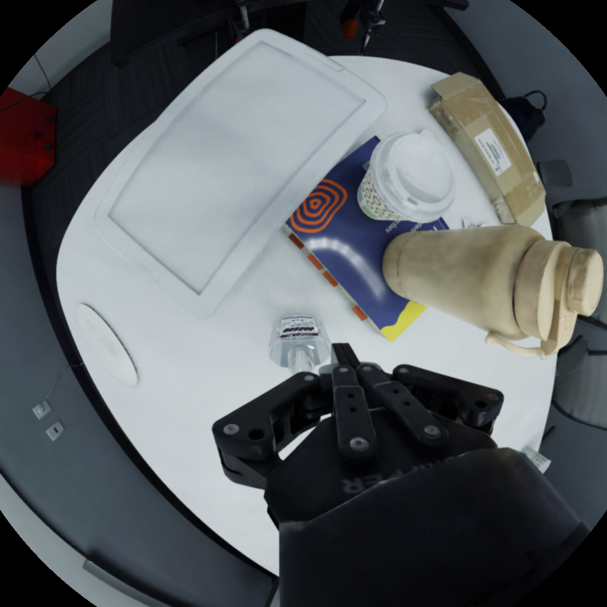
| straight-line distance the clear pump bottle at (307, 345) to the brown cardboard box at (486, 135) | 45 centimeters |
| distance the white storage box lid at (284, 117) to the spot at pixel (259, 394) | 40 centimeters |
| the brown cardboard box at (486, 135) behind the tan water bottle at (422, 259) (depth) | 6 centimeters |
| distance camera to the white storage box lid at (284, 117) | 22 centimeters |
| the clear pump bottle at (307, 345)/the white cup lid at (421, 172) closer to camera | The white cup lid |
